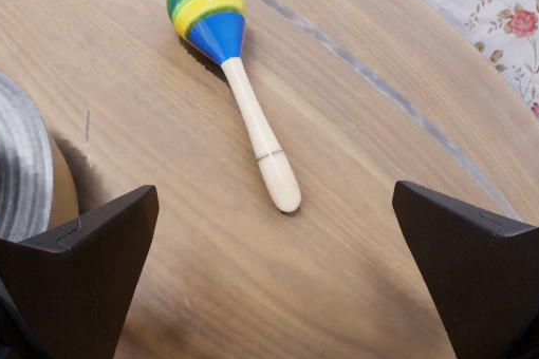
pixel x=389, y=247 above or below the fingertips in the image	below
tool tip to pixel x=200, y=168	8.2 cm
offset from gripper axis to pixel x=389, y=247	8.2 cm right, 7.7 cm down
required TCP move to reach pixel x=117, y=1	11.8 cm left, 8.8 cm up, 15.2 cm forward
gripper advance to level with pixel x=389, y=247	6.1 cm
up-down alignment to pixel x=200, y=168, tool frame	2.0 cm down
